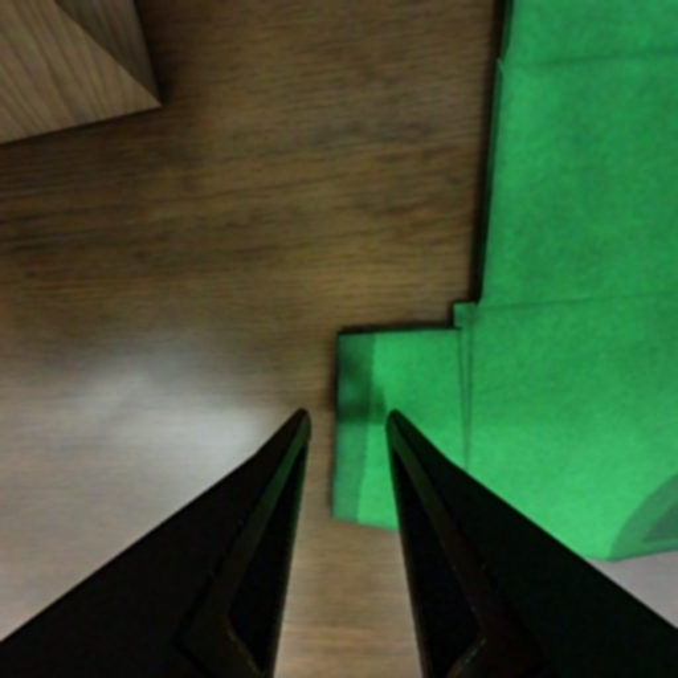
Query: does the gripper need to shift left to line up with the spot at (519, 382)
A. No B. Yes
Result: A
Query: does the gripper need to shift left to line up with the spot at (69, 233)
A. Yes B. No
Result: A
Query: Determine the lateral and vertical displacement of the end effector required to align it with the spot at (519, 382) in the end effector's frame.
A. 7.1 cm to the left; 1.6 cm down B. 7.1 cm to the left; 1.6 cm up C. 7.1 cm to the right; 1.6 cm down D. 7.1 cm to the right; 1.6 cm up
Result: D
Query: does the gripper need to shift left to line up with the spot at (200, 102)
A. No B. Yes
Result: B
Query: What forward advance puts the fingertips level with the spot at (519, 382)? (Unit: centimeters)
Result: 0.8 cm
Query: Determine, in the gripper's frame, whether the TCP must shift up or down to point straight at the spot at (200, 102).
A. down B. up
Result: B
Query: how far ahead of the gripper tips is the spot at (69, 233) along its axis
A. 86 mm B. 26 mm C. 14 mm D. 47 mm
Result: B
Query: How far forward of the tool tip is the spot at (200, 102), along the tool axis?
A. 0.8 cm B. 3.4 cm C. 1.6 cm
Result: B
